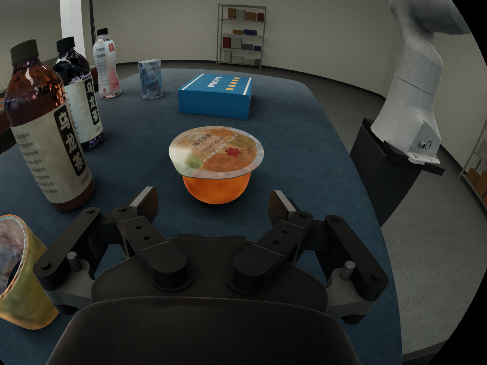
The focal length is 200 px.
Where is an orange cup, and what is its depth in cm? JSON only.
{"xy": [219, 169], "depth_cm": 16.0}
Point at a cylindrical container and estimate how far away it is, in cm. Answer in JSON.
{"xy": [155, 89], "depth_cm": 45.1}
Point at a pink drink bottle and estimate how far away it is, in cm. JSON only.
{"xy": [102, 51], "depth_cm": 39.9}
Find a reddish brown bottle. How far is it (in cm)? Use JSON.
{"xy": [37, 94], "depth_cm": 10.8}
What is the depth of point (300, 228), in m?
0.08
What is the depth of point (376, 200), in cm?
36.7
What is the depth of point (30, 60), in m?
0.10
